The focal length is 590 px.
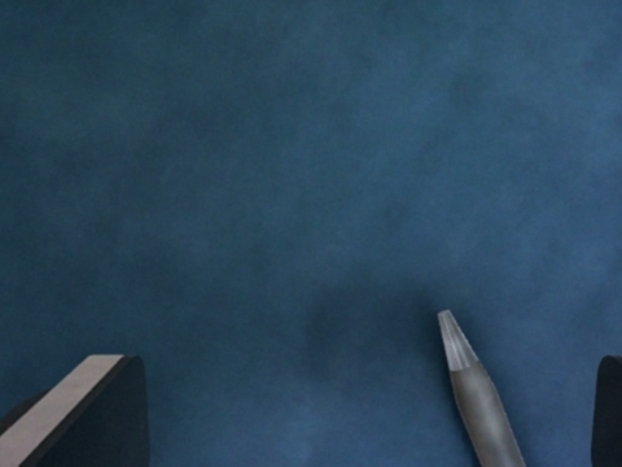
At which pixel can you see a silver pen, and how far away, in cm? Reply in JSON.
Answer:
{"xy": [498, 441], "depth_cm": 13.2}

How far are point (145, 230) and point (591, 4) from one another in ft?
0.391

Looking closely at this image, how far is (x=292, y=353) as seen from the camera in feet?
0.472

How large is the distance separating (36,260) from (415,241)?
0.092 m

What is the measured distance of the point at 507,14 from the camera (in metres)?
0.139

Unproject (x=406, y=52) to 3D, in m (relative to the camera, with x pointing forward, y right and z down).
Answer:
(0.140, 0.023, -0.043)

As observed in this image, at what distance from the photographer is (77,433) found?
0.070m

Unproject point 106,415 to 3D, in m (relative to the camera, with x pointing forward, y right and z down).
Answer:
(0.078, -0.026, 0.024)

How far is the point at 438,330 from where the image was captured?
0.465ft

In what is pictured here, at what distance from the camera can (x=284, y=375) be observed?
144 millimetres

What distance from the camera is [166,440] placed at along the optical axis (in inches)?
5.77

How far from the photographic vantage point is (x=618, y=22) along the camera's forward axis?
0.137 metres

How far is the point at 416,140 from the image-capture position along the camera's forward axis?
14.1cm

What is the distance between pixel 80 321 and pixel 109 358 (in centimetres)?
6.5

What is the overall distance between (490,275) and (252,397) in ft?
0.213
